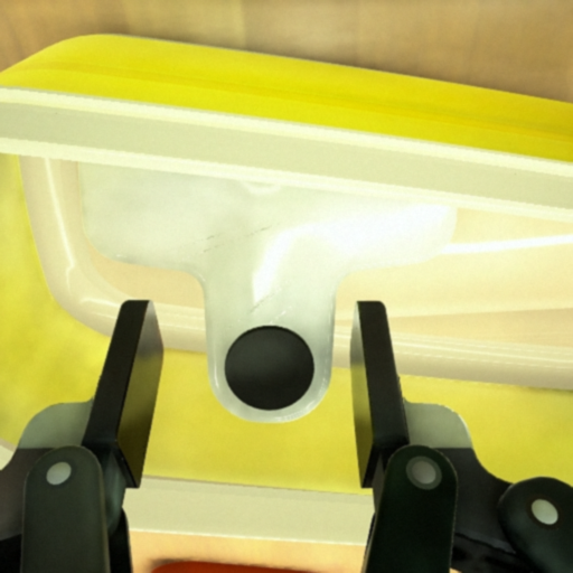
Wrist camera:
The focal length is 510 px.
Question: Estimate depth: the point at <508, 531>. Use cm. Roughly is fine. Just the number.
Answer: 8

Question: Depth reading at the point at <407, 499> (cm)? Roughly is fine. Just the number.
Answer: 8

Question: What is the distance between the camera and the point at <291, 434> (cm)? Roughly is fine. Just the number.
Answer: 16

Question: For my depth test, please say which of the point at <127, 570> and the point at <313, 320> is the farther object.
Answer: point at <313, 320>

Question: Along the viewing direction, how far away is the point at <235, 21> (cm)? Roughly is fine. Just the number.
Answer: 11

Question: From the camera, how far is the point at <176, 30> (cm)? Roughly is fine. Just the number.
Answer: 12

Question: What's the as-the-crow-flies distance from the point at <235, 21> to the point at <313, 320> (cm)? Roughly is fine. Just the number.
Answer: 7

